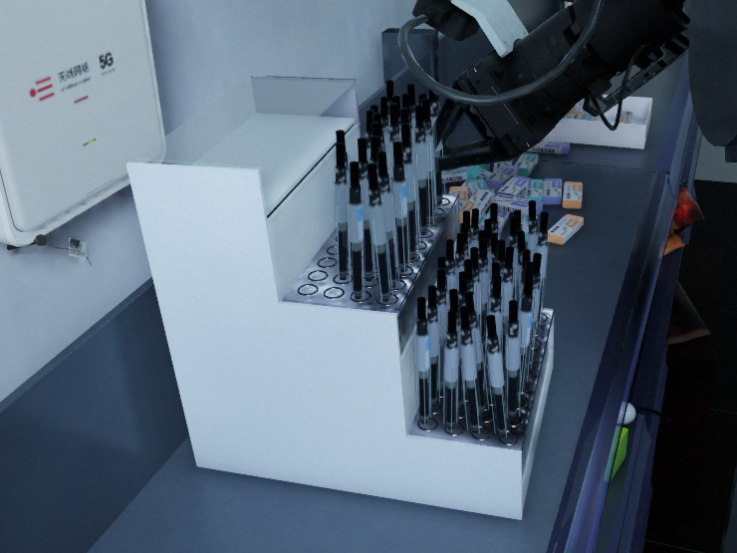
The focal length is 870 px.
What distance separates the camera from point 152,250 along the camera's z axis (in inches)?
22.26

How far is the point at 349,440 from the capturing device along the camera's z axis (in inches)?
23.43

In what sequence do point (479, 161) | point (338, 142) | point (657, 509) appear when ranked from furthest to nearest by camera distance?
point (657, 509)
point (479, 161)
point (338, 142)

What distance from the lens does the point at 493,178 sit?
1045 mm

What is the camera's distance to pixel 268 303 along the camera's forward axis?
559mm

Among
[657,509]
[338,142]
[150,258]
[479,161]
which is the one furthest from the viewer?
[657,509]

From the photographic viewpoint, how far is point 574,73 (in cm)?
55.7

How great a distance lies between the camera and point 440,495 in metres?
0.59

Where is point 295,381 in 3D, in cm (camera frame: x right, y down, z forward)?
(-4.9, 7.1, 58.3)

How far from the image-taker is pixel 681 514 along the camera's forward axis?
2.26 m

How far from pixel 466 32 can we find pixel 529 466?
0.31 m

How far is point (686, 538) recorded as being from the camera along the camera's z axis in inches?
86.20

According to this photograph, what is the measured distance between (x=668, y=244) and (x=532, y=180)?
0.72 meters

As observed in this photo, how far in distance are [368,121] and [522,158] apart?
0.58 meters

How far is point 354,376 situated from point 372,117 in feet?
0.56

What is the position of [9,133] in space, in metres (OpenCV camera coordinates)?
(-0.222, -0.089, 0.535)

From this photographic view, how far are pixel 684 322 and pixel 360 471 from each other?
1.70m

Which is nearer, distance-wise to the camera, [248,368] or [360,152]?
[360,152]

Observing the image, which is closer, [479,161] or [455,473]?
[455,473]

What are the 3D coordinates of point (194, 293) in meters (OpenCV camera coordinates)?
(-0.115, 0.011, 0.572)

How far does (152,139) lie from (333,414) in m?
0.26

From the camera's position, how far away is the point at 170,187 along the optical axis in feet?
1.76

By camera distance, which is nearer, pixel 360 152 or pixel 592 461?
pixel 360 152
